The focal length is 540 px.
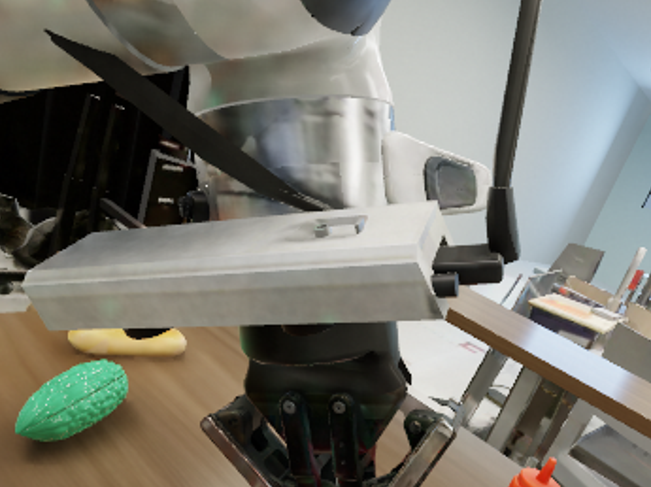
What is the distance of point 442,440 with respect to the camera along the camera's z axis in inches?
8.73

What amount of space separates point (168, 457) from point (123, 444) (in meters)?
0.033

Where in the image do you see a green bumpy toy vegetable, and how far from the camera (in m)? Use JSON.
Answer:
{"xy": [48, 414], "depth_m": 0.356}

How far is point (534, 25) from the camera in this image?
14.0cm

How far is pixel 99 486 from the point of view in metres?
0.344

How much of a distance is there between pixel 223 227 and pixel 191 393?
341 millimetres

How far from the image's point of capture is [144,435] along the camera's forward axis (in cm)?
40.8

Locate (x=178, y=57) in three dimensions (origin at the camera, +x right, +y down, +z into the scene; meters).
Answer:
(-0.039, -0.049, 0.169)

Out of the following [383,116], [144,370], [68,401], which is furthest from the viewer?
[144,370]

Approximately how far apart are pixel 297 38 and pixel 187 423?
1.169 ft

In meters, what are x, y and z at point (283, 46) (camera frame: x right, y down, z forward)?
(-0.010, -0.053, 0.168)

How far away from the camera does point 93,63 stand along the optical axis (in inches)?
6.36

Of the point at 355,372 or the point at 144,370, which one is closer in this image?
the point at 355,372

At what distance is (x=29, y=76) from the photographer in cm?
17.5

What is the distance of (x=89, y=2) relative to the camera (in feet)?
0.485

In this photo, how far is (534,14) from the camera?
140mm
